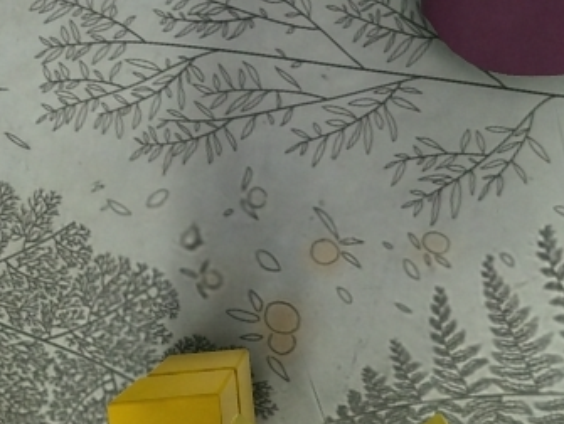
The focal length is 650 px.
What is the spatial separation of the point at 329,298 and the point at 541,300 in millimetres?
65

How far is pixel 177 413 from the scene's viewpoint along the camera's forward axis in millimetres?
150

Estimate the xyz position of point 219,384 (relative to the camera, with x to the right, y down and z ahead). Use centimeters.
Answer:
(-1.5, 4.2, 15.8)

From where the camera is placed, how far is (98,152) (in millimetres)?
203

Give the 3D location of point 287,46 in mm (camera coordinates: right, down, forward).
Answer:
(2, -50, 199)

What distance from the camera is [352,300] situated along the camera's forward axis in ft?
0.647

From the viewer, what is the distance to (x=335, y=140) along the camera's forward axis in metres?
0.198

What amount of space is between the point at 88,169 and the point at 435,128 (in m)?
0.107

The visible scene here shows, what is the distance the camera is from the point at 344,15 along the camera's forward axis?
0.198m

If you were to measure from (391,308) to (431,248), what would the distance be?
22mm

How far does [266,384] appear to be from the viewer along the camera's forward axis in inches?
7.84

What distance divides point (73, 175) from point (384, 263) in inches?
3.92

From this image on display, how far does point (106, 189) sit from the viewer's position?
0.203 m

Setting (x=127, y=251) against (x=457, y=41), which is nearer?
(x=457, y=41)

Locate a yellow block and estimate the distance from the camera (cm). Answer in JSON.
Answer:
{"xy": [209, 359], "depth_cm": 18.8}

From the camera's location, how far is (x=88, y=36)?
8.03 inches
